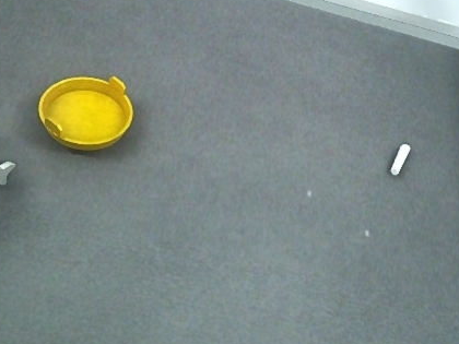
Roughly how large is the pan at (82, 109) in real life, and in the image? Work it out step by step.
Physical size ≈ 8.7 cm
Opposite edges: (39, 115), (133, 112)
Apparent size = √((133 − 39)² + (115 − 112)²) = 94 px
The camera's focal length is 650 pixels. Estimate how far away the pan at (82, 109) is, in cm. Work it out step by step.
Distance = focal length × physical size / apparent size = 650 × 8.7 / 94 = 60.2 cm
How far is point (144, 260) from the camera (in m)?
0.574
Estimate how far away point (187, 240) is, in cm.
59.6
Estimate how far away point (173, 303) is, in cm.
55.5
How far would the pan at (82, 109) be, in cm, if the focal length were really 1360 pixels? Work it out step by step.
Distance = focal length × physical size / apparent size = 1360 × 8.7 / 94 = 125.9 cm
